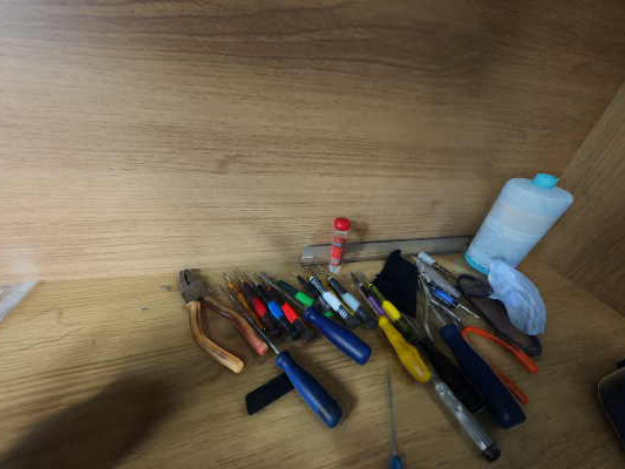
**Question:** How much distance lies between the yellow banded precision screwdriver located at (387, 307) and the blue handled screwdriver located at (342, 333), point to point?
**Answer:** Approximately 0.08m.

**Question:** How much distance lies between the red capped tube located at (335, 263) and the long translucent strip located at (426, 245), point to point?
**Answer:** Approximately 0.19m.

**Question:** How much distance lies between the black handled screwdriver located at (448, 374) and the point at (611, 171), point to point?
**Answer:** Approximately 0.43m.

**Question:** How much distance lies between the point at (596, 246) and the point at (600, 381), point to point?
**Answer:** Approximately 0.24m.

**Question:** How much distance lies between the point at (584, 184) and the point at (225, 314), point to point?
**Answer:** Approximately 0.61m.

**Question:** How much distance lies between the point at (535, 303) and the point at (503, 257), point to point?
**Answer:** Approximately 0.10m.

